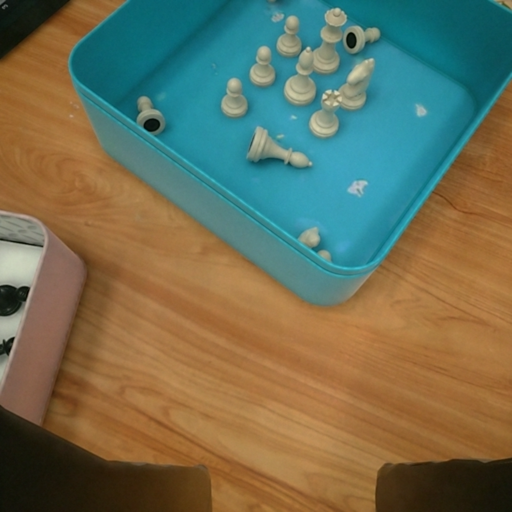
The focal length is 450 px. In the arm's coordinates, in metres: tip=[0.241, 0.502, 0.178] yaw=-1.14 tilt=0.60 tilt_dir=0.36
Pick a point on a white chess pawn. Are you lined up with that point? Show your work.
White chess pawn: pixel (259, 70)
Going straight down, the gripper lands at: (255, 430)
Offset right in the picture: about 0.003 m
Offset up in the picture: about 0.210 m
Picture right, in the arm's axes = (cos(yaw), sin(yaw)) = (cos(-1.14), sin(-1.14)) = (0.418, -0.909)
Picture up, in the arm's axes = (-sin(yaw), cos(yaw)) = (0.909, 0.418)
Move = offset right * picture right + offset up * picture up = 0.003 * (0.418, -0.909) + 0.210 * (0.909, 0.418) = (0.192, 0.085) m
Target = tip + move = (0.241, 0.502) + (0.192, 0.085) = (0.433, 0.587) m
Distance to move = sqrt(0.192^2 + 0.085^2) = 0.210 m
Lined up (within 0.02 m)? 0.210 >= 0.02, so no
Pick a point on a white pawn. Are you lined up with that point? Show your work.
White pawn: pixel (156, 126)
Going straight down, the gripper lands at: (255, 430)
Offset right in the picture: about -0.058 m
Offset up in the picture: about 0.170 m
Picture right, in the arm's axes = (cos(yaw), sin(yaw)) = (cos(-1.14), sin(-1.14)) = (0.418, -0.909)
Picture up, in the arm's axes = (-sin(yaw), cos(yaw)) = (0.909, 0.418)
Move = offset right * picture right + offset up * picture up = -0.058 * (0.418, -0.909) + 0.170 * (0.909, 0.418) = (0.130, 0.124) m
Target = tip + move = (0.241, 0.502) + (0.130, 0.124) = (0.371, 0.626) m
Distance to move = sqrt(0.130^2 + 0.124^2) = 0.180 m
Lined up (within 0.02 m)? 0.180 >= 0.02, so no
